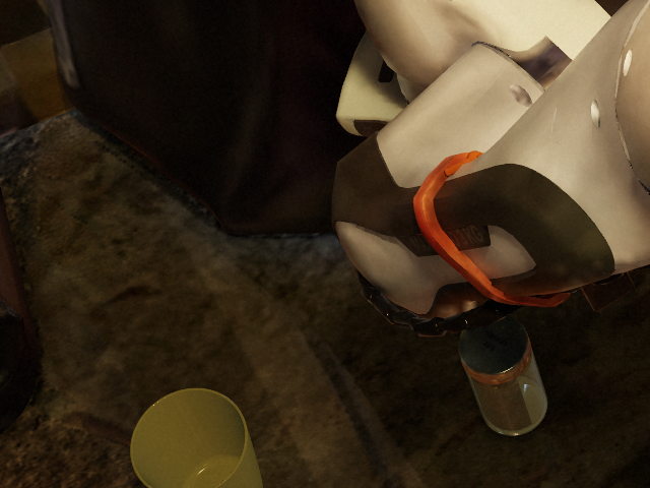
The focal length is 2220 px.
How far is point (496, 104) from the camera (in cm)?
103.0
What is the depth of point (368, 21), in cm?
109.7
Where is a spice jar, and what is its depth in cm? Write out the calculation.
Pixel: (512, 399)
Edge pixels: (479, 408), (543, 385)
Size in pixels = sqrt((543 - 479)^2 + (408 - 385)^2) = 68 px
True size: about 4.3 cm
Depth = focal length * true size / size in pixels = 2220 * 4.3 / 68 = 140.4 cm
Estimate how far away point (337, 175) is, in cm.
105.6
